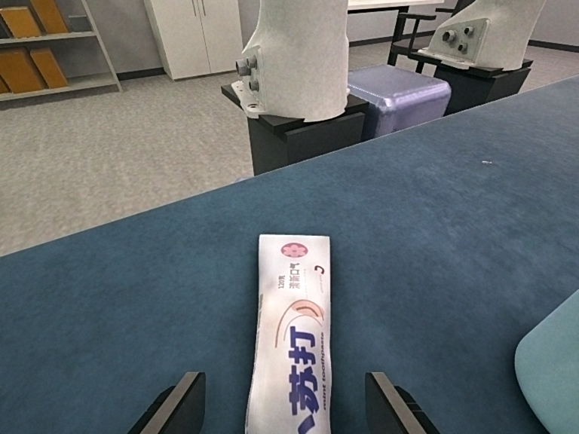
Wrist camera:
<question>What's the horizontal offset of the point at (358, 313) from the tool tip in this view? Reply in plain English.</question>
<answer>The lateral shift required before the jaws line up with the point at (358, 313) is 4.5 cm to the right.</answer>
<question>What's the horizontal offset of the point at (556, 186) from the tool tip in this view? Reply in plain English.</question>
<answer>The lateral shift required before the jaws line up with the point at (556, 186) is 26.9 cm to the right.</answer>
<question>What's the horizontal offset of the point at (226, 367) from the tool tip in this view? Reply in plain English.</question>
<answer>The lateral shift required before the jaws line up with the point at (226, 367) is 3.3 cm to the left.</answer>
<question>in gripper-cam coordinates, is the point at (556, 186) an up move or a down move? Reply in plain English.</question>
<answer>In the gripper's camera frame, the direction toward the point at (556, 186) is up.</answer>
<question>Gripper needs to face the white toothpaste tube at (286, 322). What's the shift across and up/down? Reply in plain English.</question>
<answer>In the wrist camera view, aligning the jaws with the white toothpaste tube at (286, 322) takes a move of 0.0 cm to the right and 2.3 cm up.</answer>
<question>What's the forward offset of the white toothpaste tube at (286, 322) from the fingertips along the tool axis? Reply in plain English.</question>
<answer>The remaining forward travel before the fingers are even with the white toothpaste tube at (286, 322) is 2.1 cm.</answer>
<question>Approach-axis distance from fingertips to the point at (226, 367), please. Reply in plain English.</question>
<answer>The forward offset of the point at (226, 367) from the gripper's fingertips along the gripper's pointing direction is 3.3 cm.</answer>
<question>What forward advance puts the fingertips level with the point at (556, 186)? Reply in plain English.</question>
<answer>In the gripper's forward direction, the gap from the tips to the point at (556, 186) measures 14.3 cm.</answer>
